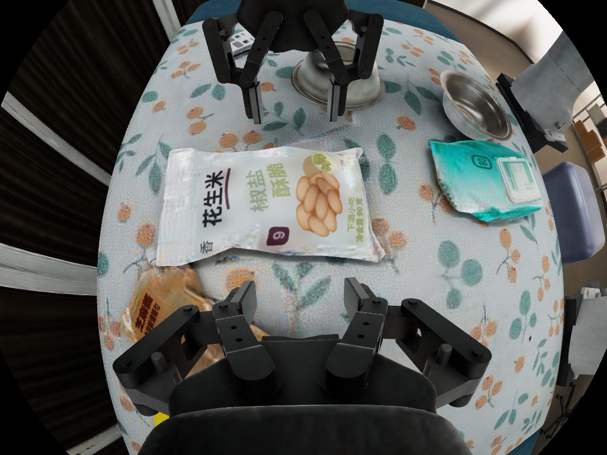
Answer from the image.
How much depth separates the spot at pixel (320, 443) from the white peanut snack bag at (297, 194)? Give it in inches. 5.8
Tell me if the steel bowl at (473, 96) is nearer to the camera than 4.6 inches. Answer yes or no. no
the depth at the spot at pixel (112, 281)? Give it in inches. 7.3
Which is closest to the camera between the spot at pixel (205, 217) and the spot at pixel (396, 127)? spot at pixel (205, 217)
